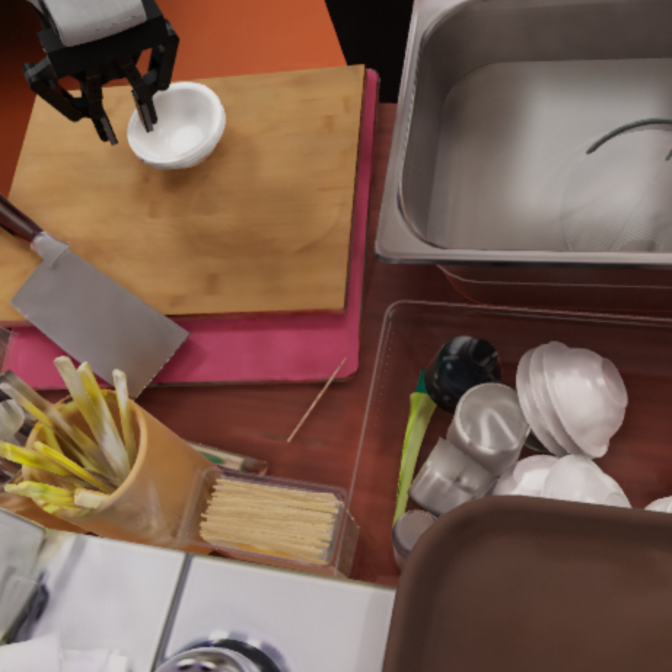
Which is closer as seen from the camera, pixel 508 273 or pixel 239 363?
pixel 508 273

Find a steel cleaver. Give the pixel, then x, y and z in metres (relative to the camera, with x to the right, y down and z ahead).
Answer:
(145, 334), at (-0.173, -0.001, 0.828)

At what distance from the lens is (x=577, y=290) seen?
27.29 inches

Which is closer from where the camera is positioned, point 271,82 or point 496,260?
point 496,260

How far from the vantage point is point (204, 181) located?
890 millimetres

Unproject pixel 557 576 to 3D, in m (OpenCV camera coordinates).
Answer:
(0.128, 0.139, 0.506)

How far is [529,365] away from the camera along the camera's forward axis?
67.7 centimetres

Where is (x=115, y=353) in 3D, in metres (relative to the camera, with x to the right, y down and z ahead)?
(-0.199, 0.016, 0.827)

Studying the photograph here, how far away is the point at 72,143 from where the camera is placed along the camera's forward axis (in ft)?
3.133

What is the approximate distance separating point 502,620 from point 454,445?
19.8 cm

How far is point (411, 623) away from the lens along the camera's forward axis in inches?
20.06

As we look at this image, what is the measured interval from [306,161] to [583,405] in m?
0.380

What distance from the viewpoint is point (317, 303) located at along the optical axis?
799 mm

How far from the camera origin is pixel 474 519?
52.4 cm

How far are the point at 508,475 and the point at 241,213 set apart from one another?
373 millimetres

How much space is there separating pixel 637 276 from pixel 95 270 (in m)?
0.505

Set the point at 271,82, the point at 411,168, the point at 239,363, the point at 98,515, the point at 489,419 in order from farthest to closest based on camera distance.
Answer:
the point at 271,82, the point at 239,363, the point at 411,168, the point at 489,419, the point at 98,515

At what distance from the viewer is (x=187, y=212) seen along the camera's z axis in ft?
2.883

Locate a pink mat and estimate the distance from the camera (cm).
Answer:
[213,347], 82.5 cm
